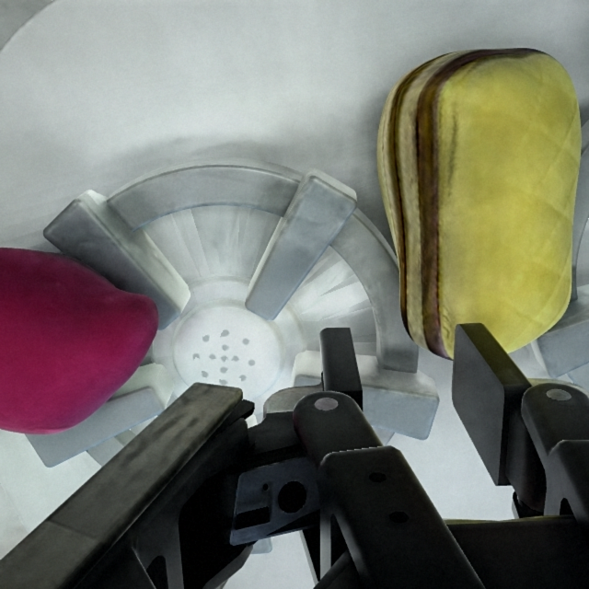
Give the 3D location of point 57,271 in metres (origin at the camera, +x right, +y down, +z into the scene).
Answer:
(-0.066, -0.006, 0.194)

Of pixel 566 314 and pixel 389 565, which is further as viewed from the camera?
pixel 566 314

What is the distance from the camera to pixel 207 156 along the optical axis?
228 millimetres

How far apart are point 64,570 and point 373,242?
16.0cm

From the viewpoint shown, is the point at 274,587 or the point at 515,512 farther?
the point at 274,587

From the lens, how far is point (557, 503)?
0.104m

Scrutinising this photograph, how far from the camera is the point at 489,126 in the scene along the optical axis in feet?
0.561

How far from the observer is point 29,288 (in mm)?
188

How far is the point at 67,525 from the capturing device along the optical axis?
8.8 cm

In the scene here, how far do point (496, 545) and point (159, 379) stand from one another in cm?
16.2

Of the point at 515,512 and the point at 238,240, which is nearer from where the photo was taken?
the point at 515,512

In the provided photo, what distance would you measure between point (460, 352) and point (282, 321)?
0.279 feet

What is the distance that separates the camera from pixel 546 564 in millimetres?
88

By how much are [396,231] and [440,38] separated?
62mm

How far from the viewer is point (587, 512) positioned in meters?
0.090

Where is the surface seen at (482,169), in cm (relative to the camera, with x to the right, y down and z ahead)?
(4.7, -3.1, 17.5)

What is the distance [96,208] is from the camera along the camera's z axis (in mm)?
212
